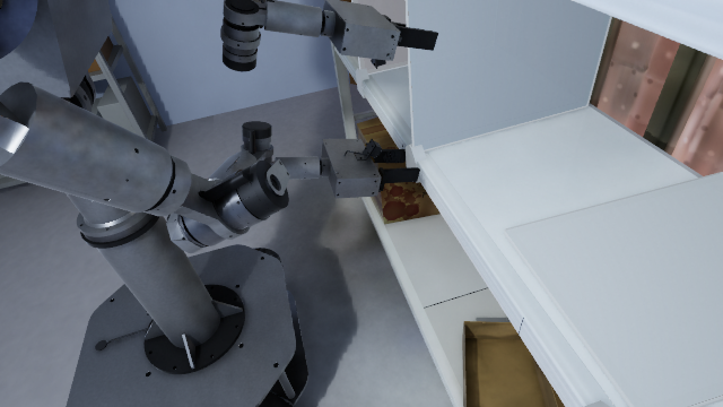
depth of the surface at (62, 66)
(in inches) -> ~19.1 inches
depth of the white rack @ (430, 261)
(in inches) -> ~54.5 inches
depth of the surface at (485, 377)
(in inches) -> ~42.3 inches
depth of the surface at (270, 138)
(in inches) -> ~28.5 inches
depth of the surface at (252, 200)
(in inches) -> ~17.2 inches
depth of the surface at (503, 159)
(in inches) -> ~30.9 inches
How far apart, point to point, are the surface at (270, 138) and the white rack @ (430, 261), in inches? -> ~32.6 inches
